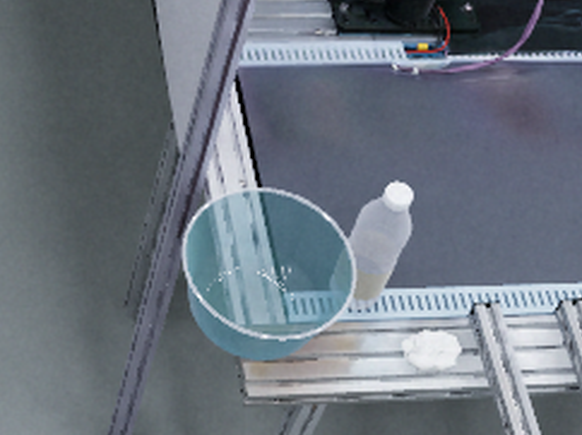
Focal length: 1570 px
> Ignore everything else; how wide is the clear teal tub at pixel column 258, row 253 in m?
0.20 meters.
